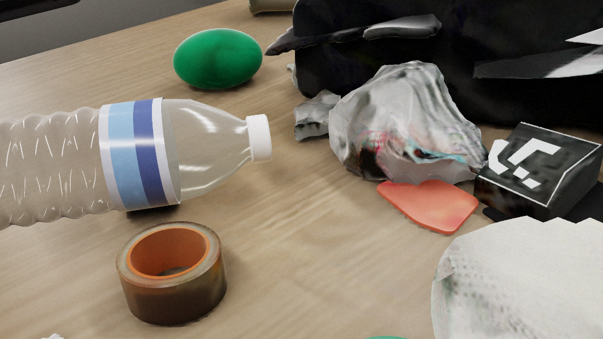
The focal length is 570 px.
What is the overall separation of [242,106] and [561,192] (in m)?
0.248

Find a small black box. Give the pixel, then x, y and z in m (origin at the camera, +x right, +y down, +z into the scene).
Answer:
[561,179], at (0.136, 0.005, 0.299)

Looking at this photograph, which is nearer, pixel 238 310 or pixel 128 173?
pixel 238 310

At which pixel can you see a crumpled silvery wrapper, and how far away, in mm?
[388, 136], 319 mm

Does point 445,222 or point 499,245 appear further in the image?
point 445,222

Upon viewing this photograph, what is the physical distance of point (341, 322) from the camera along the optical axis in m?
0.253

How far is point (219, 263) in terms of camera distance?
261mm

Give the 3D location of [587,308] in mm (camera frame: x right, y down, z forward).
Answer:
(88, 43, 177)

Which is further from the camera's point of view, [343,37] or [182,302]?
[343,37]

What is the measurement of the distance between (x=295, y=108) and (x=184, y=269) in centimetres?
15.7

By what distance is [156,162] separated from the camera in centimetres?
30.1

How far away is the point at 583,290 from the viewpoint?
0.182 metres

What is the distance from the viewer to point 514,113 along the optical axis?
0.377 meters

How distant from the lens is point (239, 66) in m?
0.464

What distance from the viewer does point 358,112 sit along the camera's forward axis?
0.346 meters

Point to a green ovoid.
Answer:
(232,55)

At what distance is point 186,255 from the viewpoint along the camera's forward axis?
287 millimetres

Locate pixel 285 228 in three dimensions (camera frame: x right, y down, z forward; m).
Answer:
(-0.009, 0.032, 0.314)

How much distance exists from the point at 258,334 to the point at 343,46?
0.226 m

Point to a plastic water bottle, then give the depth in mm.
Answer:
(100,152), 297 mm

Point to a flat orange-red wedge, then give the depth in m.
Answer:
(431, 211), 0.314 m

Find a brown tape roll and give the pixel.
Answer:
[165, 252]

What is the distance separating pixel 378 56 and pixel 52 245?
241 millimetres
